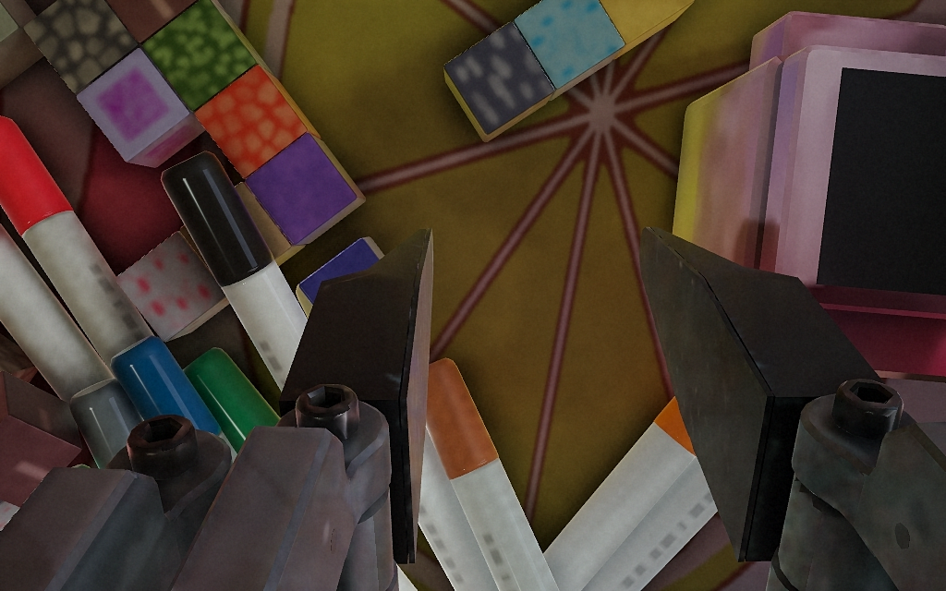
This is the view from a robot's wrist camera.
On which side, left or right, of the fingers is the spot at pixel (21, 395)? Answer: left
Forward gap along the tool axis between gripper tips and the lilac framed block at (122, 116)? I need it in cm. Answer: about 7 cm
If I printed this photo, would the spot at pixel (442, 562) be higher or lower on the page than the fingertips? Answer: lower
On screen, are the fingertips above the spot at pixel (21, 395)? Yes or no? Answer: yes
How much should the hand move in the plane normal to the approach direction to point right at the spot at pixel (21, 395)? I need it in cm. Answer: left 12 cm, down 6 cm
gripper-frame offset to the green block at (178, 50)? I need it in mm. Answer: left 80 mm, up 16 mm, forward 81 mm
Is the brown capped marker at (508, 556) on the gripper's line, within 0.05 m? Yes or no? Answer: no
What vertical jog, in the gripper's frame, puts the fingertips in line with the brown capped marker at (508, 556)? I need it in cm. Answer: down 10 cm
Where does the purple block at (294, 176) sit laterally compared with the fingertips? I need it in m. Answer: left 0.05 m
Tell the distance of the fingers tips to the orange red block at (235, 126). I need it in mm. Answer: about 100 mm
